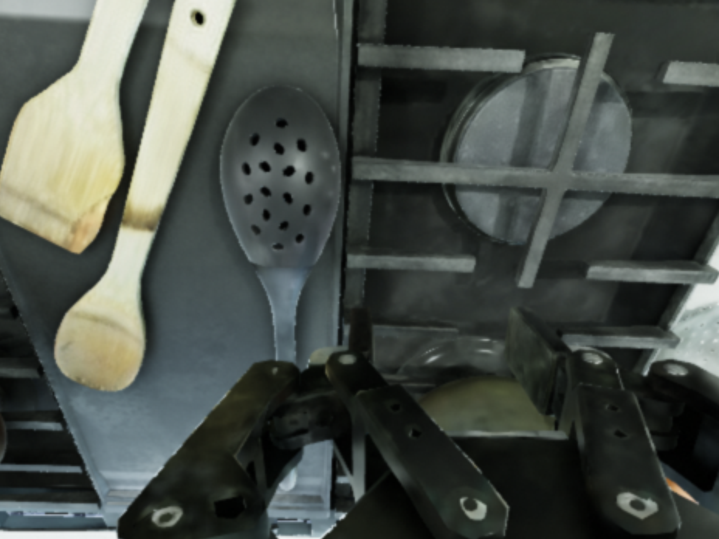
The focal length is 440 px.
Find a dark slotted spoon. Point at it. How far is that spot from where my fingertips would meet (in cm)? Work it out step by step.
Where the fingertips would meet: pixel (437, 328), depth: about 16.9 cm
Dark slotted spoon: pixel (268, 259), depth: about 26.4 cm
Ahead = object depth - fingertip depth = 26.4 - 16.9 = 9.5 cm
Right of the fingertips: about -8.1 cm
Down from the fingertips: about -3.7 cm
Straight-line distance = sqrt(ahead^2 + right^2 + down^2) = sqrt(9.5^2 + (-8.1)^2 + (-3.7)^2) = 13.0 cm
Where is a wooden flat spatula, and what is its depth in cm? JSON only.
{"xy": [72, 166], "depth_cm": 25.9}
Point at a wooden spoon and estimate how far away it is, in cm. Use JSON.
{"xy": [104, 352], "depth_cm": 33.9}
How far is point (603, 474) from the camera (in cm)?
7.5
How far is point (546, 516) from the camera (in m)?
0.075
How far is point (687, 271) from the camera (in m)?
0.300
